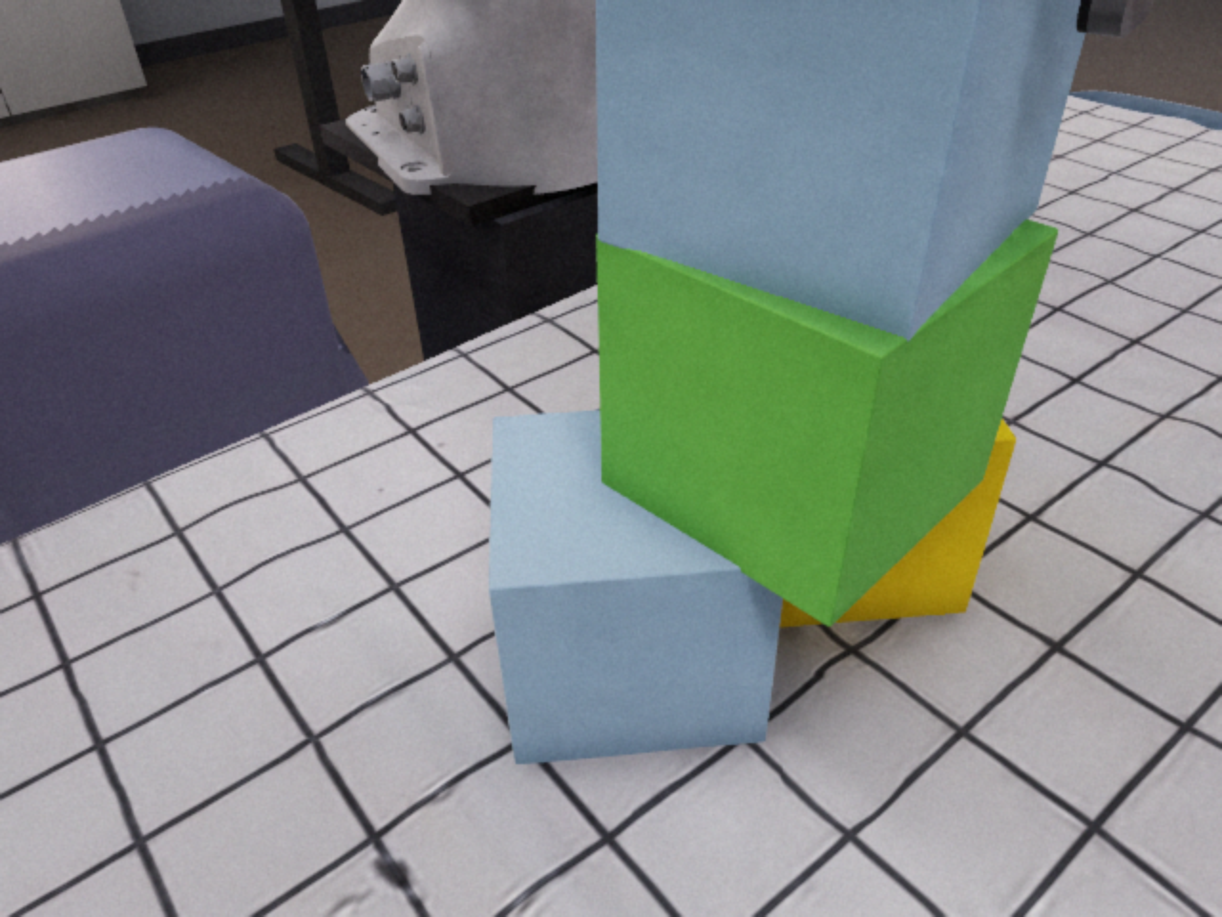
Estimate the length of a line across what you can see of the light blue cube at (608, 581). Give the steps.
Real size ≈ 5.9 cm
Edge pixels: (488, 592), (740, 569)
Size in pixels = √((740 - 488)² + (592 - 569)²) = 253 px
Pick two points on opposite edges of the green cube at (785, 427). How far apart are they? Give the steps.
Real size ≈ 9.6 cm
Edge pixels: (601, 434), (1000, 420)
Size in pixels = √((1000 - 601)² + (434 - 420)²) = 399 px
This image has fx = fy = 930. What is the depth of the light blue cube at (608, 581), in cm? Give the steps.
Distance = focal length × real size / size in pixels = 930 × 5.9 / 253 = 21.7 cm
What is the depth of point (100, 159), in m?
0.570
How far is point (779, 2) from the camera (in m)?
0.148
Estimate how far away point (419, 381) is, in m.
0.412
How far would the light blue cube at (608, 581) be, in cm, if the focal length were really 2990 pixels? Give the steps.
Distance = focal length × real size / size in pixels = 2990 × 5.9 / 253 = 69.7 cm
